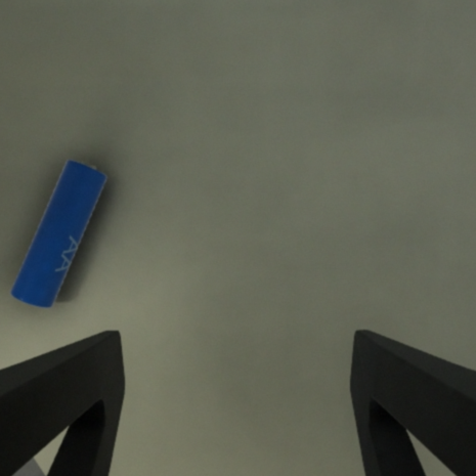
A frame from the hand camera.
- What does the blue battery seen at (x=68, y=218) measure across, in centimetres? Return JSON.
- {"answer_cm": 1.4}
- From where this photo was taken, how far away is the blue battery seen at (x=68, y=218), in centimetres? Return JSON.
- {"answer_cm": 16.5}
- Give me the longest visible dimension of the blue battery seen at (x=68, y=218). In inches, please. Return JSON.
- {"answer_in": 1.9}
